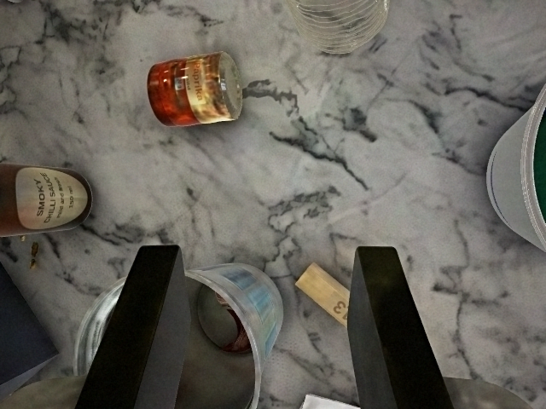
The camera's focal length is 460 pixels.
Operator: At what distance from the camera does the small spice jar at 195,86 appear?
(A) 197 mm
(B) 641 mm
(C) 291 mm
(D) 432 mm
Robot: (C) 291 mm
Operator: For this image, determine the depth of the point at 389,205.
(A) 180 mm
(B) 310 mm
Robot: (B) 310 mm
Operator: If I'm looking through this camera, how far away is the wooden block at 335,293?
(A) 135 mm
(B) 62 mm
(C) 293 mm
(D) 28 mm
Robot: (C) 293 mm
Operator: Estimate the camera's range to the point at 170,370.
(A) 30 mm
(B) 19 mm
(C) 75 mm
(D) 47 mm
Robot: (C) 75 mm
